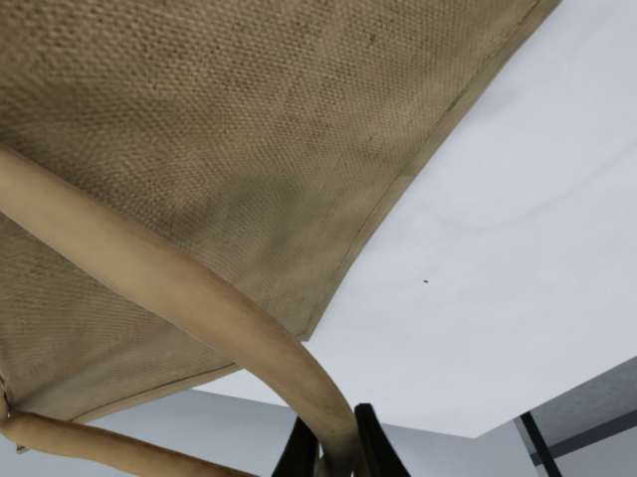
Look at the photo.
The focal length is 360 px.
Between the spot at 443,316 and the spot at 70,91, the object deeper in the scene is the spot at 443,316.
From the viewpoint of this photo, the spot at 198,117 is 6.0 in away.
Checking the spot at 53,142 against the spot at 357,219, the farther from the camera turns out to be the spot at 357,219.
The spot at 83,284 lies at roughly 6.3 in from the camera.
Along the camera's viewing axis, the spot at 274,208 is 9.1 in out.
